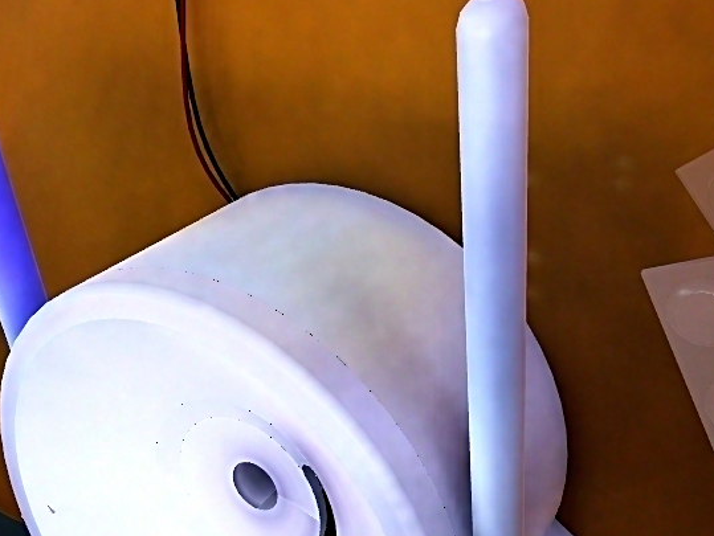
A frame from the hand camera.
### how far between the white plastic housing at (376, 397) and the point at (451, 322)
1.0in

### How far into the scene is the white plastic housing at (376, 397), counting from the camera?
5.5in

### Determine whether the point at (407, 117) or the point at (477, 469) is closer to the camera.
the point at (477, 469)

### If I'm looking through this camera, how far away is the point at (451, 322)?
6.3in

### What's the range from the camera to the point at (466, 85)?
4.0in

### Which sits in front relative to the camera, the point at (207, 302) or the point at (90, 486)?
the point at (207, 302)

